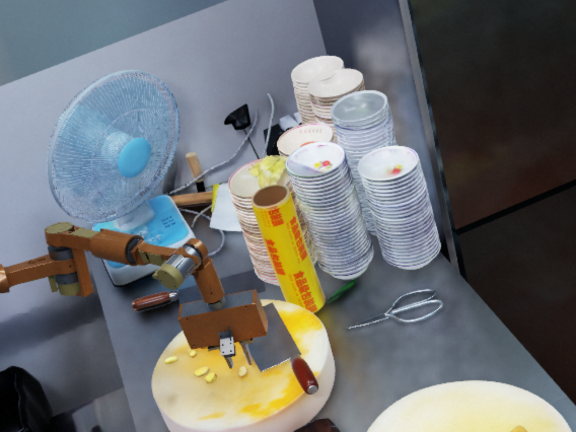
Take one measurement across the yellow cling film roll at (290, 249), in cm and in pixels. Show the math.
True size ~ 8.5 cm
Endpoints: (268, 257), (306, 244)
Apparent size = sqrt((306 - 268)**2 + (257 - 244)**2) = 40 px
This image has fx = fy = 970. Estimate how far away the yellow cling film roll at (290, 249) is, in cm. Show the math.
Distance from the camera = focal length * true size / apparent size = 970 * 8.5 / 40 = 206.1 cm
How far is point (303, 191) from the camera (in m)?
2.064
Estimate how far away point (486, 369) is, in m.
1.913
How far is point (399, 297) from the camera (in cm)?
214.5
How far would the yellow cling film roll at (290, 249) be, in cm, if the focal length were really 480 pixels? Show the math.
Distance from the camera = focal length * true size / apparent size = 480 * 8.5 / 40 = 102.0 cm
